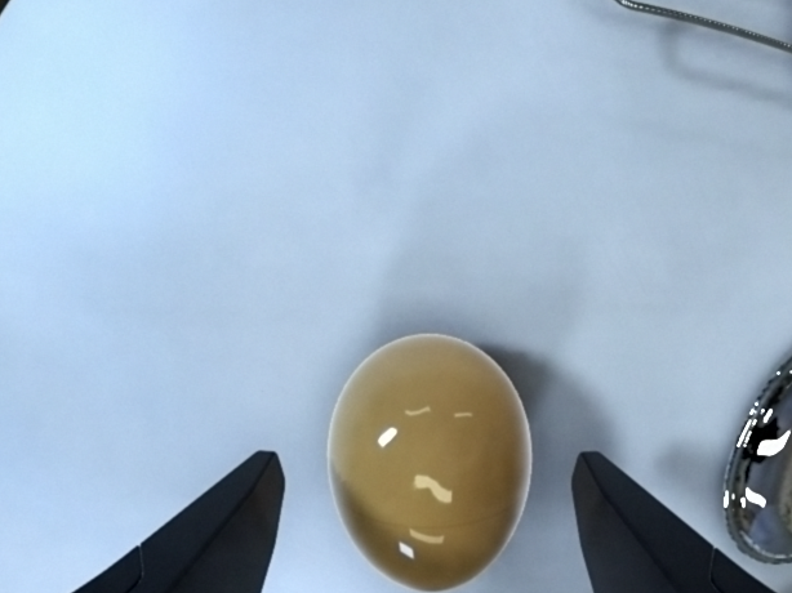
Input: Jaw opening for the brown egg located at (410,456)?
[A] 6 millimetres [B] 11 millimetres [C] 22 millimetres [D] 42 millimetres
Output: D
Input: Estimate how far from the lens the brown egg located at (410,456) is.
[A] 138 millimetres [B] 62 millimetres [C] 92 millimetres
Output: C
